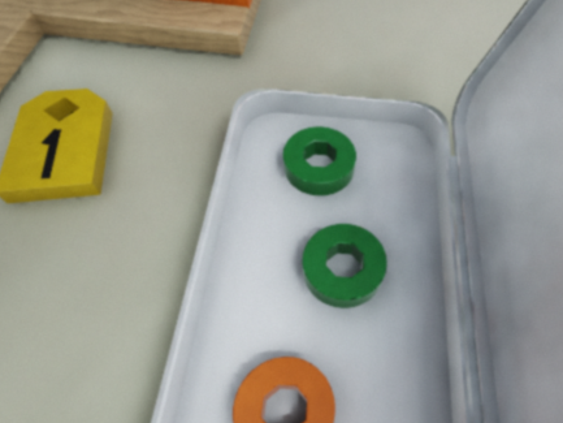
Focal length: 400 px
Looking through the camera, the green ring at column 333, row 238 is about 142 millimetres away.
Checking the spot at column 320, row 346 against the spot at column 273, row 74, the one with less depth is the spot at column 320, row 346.
The camera is separated from the tag at column 60, row 149 by 184 millimetres.
The spot at column 509, row 70 has a depth from the camera of 140 millimetres.
